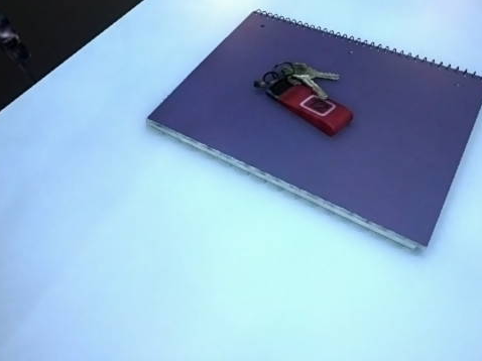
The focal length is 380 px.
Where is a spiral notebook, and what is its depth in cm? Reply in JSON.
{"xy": [424, 132], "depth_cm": 33.0}
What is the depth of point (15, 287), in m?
0.290
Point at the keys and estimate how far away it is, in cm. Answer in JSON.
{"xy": [290, 88], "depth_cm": 36.3}
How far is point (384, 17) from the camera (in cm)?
45.2
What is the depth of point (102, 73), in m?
0.432
